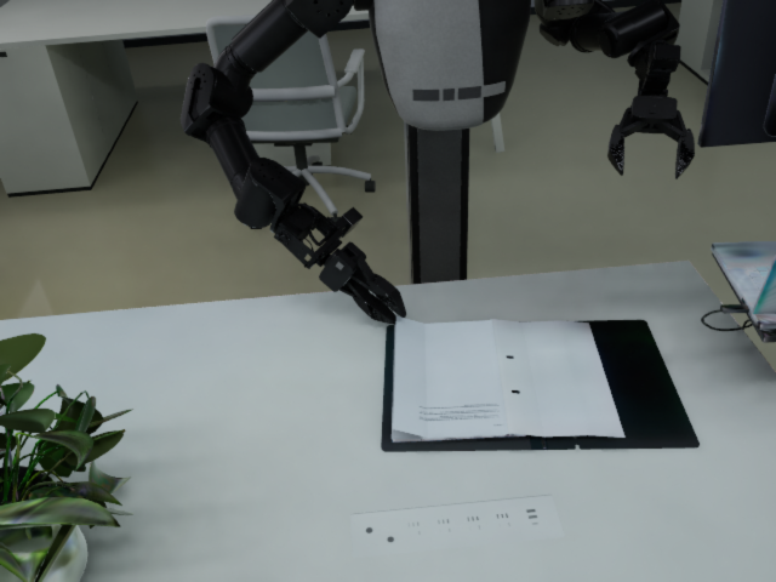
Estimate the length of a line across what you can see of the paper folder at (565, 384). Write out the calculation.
Actual size ≈ 49.4 cm
Opposite edges: (384, 384), (673, 384)
Size in pixels = 673 - 384 = 289 px
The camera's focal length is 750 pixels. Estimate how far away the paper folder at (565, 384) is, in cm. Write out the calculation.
Distance = focal length · actual size / size in pixels = 750 · 49.4 / 289 = 128.2 cm
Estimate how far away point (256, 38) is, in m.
1.429
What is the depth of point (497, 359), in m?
1.329
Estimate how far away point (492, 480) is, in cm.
112.7
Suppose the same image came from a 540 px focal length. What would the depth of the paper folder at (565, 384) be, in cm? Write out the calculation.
Distance = focal length · actual size / size in pixels = 540 · 49.4 / 289 = 92.3 cm
